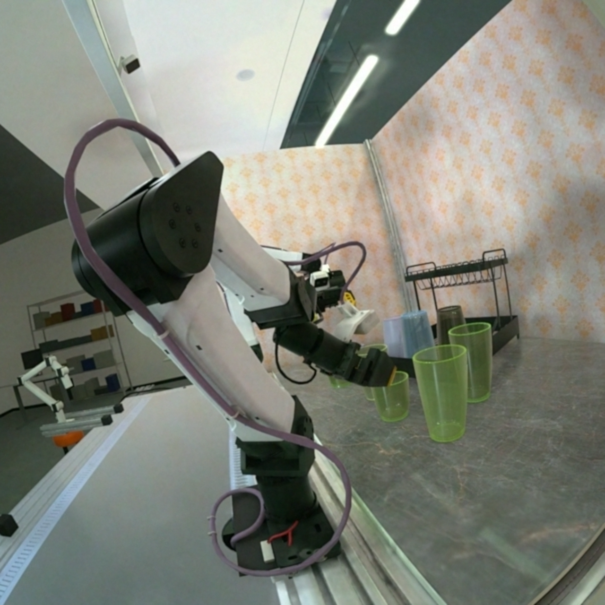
Would you say the green clear cup seen at (x=448, y=378) is behind the black wire dish rack seen at (x=511, y=329), depth-wise, from the camera's view? (Y/N)
N.
What is the depth value of the surface at (x=448, y=171)? [centimeters]
93.2 centimetres.
Distance of the surface at (x=286, y=535) from camera < 60 centimetres? (Y/N)
Y.
What's the camera depth reading for the surface at (x=353, y=346)? [centimeters]
46.9 centimetres.
What's the camera's distance to the surface at (x=573, y=404)? [centimeters]
34.6 centimetres.
Depth of the surface at (x=425, y=168) from the viewer? [centimeters]
104.5 centimetres.
How far off is the surface at (x=604, y=177) from whoever took this picture? [centimeters]
40.7 centimetres.
